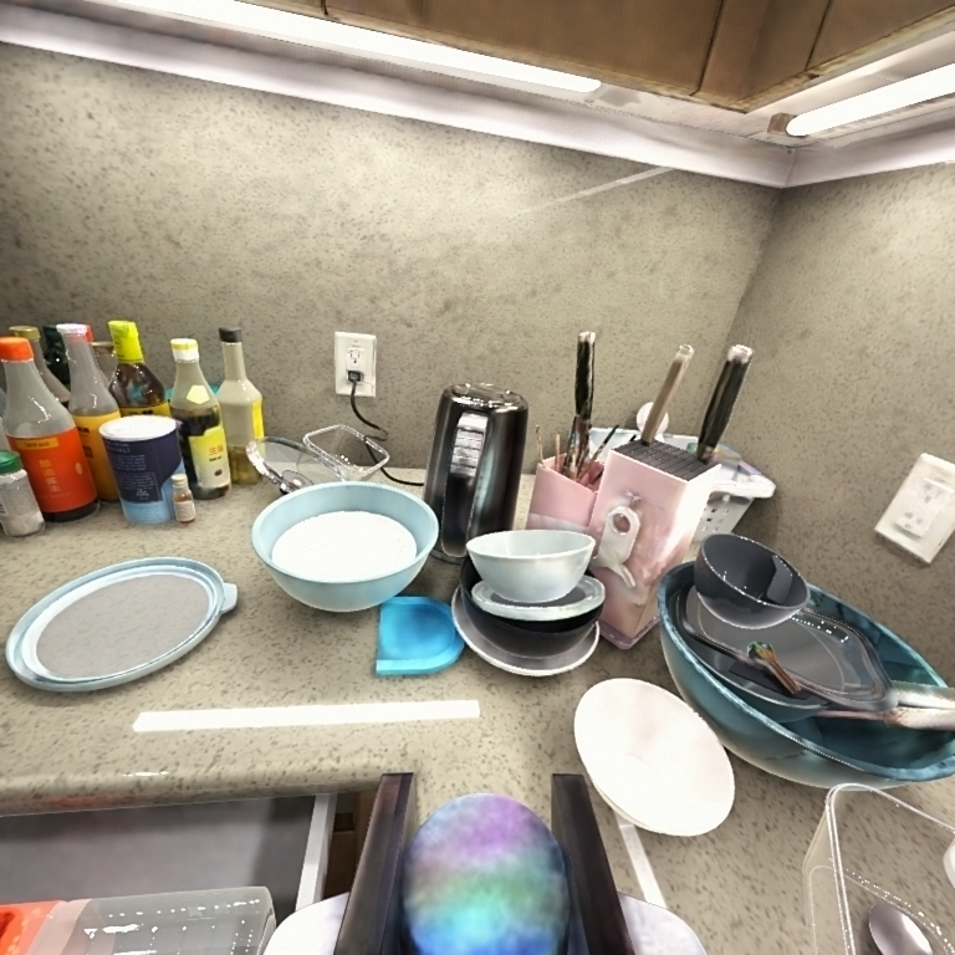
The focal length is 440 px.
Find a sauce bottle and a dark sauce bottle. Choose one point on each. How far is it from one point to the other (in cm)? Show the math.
Sauce bottle: pixel (197, 403), depth ≈ 64.7 cm
Dark sauce bottle: pixel (131, 391), depth ≈ 64.3 cm
Gap in the image plane ≈ 9.7 cm
Depth gap = 64.7 − 64.3 = 0.4 cm
Total distance = √(gap in the image plane² + depth gap²) = √(9.7² + 0.4²) = 9.7 cm
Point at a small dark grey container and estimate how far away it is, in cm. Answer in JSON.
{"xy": [733, 568], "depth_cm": 51.3}
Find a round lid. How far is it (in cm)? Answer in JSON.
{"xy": [101, 616], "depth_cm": 48.5}
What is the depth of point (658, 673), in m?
0.514
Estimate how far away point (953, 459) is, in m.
0.511
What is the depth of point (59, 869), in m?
0.392
